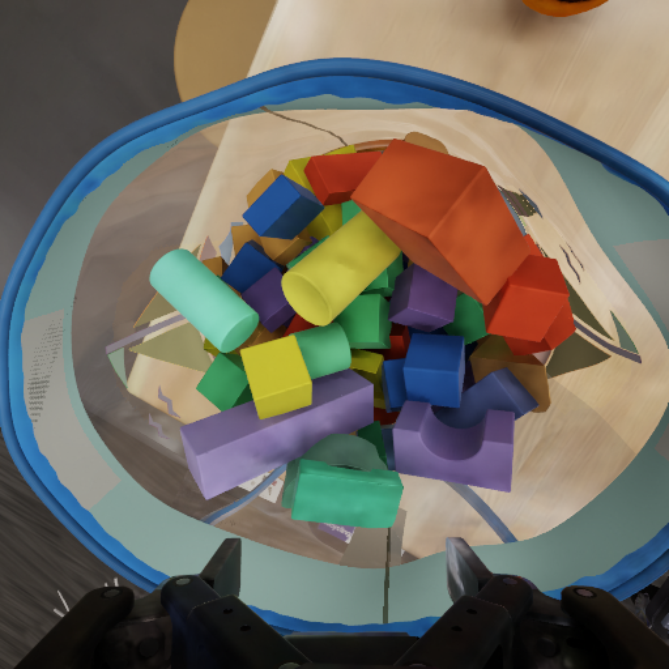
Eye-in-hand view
distance from camera to the purple arch located at (490, 463)?
26.5 centimeters
What's the distance from my viewpoint to the green cylinder located at (188, 293)?
29.0 centimeters
What's the distance from my viewpoint to the yellow cylinder located at (340, 260)?
25.4 centimeters
The yellow cube located at (284, 386) is how far from the camera?
26.1 centimeters
Work out how far the green rectangular block located at (332, 505) is from the camera's viewpoint.
27.2 centimeters
